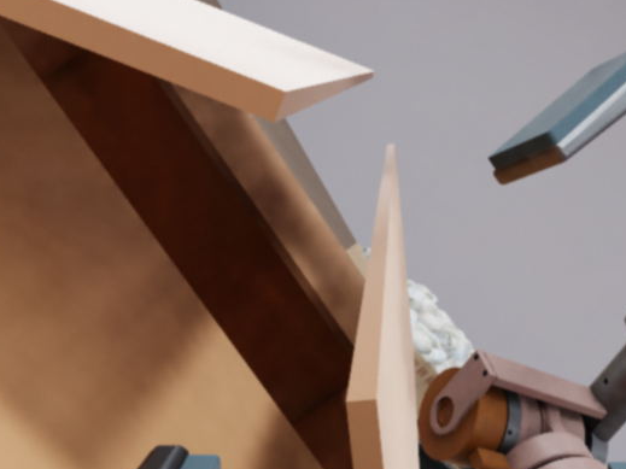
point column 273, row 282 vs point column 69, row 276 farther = Point column 273, row 282
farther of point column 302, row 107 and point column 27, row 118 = Point column 27, row 118
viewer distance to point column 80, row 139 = 18.4 centimetres
